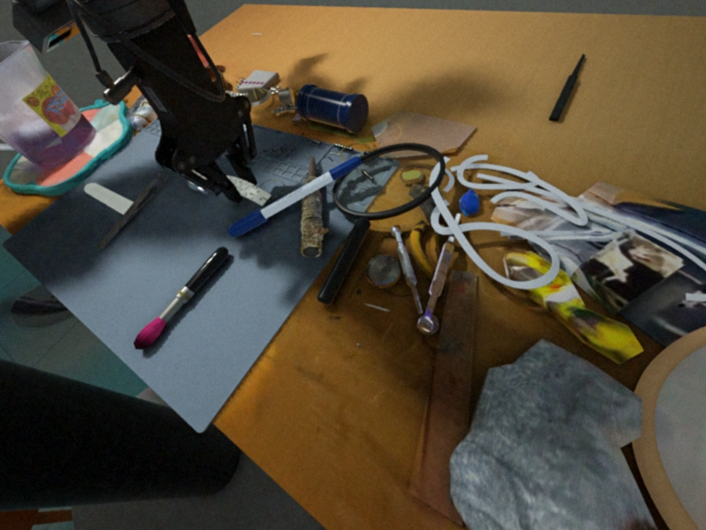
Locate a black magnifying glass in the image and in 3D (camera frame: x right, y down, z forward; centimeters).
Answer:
(357, 191), at (0.4, -6.6, 29.8)

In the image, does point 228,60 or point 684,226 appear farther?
point 228,60

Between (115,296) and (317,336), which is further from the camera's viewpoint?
(115,296)

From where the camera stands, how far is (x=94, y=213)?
374 millimetres

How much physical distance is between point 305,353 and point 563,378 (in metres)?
0.159

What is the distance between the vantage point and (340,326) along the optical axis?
0.245 meters

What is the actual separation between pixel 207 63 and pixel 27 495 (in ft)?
1.879

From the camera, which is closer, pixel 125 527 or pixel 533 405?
pixel 533 405

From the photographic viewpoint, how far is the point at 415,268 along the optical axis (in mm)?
260

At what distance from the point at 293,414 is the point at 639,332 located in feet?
0.732

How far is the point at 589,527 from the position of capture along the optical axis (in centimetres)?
14.4

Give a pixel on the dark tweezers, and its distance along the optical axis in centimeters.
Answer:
(141, 201), 35.9 centimeters

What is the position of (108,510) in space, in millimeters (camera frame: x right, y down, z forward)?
(-477, 479, 623)

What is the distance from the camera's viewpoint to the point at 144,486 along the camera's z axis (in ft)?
1.410

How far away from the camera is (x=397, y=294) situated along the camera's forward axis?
0.822ft

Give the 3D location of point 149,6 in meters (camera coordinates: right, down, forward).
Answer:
(-0.114, -0.144, 0.183)

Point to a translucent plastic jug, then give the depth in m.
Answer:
(10,68), 0.358 m

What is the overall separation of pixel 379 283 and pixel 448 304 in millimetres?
52

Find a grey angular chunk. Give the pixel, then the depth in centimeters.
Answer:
[509,485], 16.5 centimeters

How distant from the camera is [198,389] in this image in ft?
0.771

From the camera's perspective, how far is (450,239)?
0.253 meters
